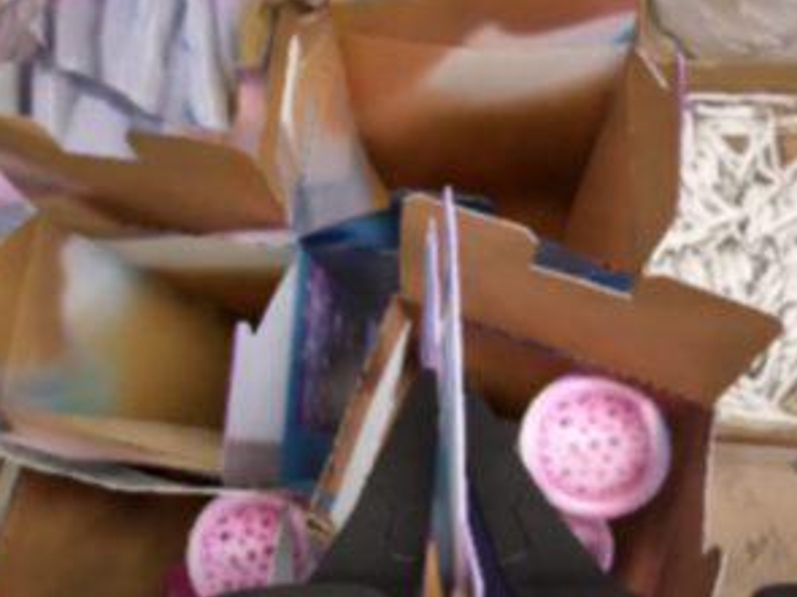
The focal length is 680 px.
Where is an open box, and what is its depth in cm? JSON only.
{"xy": [152, 333], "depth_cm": 37.8}
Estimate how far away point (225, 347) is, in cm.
48.3
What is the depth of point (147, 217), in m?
0.271
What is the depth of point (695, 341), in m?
0.205
